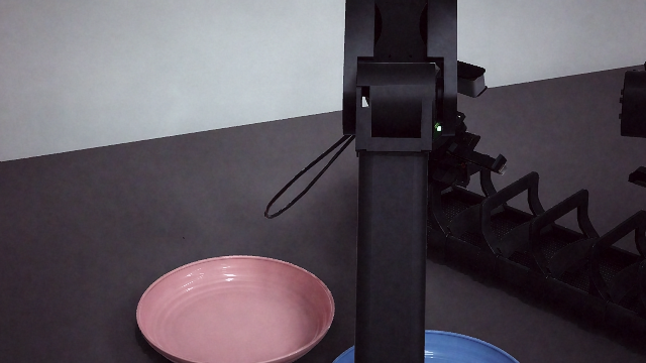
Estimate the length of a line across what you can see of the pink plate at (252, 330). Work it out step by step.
Actual size ≈ 20.0 cm
Edge pixels: (137, 309), (334, 309)
Size in the image = 334 - 137 = 197 px
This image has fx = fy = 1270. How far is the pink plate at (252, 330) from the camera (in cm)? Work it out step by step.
Distance from the camera = focal length × actual size / size in the image = 1270 × 20.0 / 197 = 128.9 cm
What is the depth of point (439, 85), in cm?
95.1
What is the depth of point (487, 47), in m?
1.813
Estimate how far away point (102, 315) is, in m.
1.316
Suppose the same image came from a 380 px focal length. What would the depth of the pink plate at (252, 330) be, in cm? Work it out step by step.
Distance from the camera = focal length × actual size / size in the image = 380 × 20.0 / 197 = 38.6 cm
